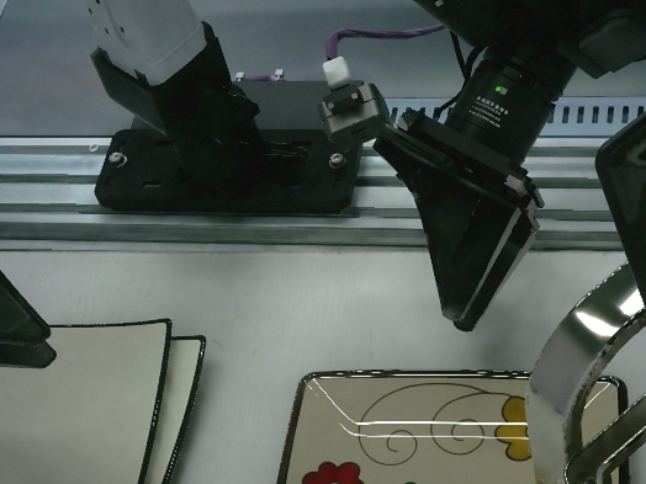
**Question:** Who's farther from the camera here, the spot at 354,180 or the silver metal dish rack at pixel 592,341?
**Answer:** The spot at 354,180.

**Question:** Who's farther from the camera here, the spot at 397,377 or the spot at 329,242?
**Answer:** The spot at 329,242.

**Question:** Looking at this photo, what's the depth of the spot at 4,387?
**Answer:** About 105.5 cm.

